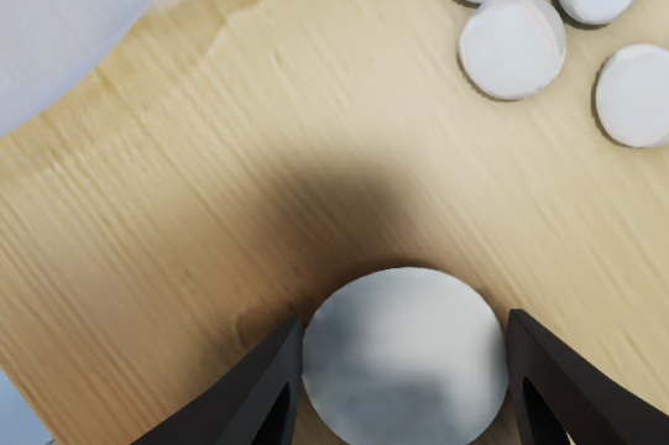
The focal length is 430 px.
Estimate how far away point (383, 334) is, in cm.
10.5
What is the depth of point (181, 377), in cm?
13.3
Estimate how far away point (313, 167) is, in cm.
12.8
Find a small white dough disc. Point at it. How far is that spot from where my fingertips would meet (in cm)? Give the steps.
Where the fingertips would meet: pixel (403, 332), depth ≈ 10.6 cm
Small white dough disc: pixel (390, 326), depth ≈ 10.5 cm
Ahead = object depth - fingertip depth = 10.5 - 10.6 = -0.1 cm
Right of the fingertips ≈ -0.3 cm
Down from the fingertips ≈ -0.2 cm
Straight-line distance = √(ahead² + right² + down²) = √((-0.1)² + (-0.3)² + (-0.2)²) = 0.4 cm
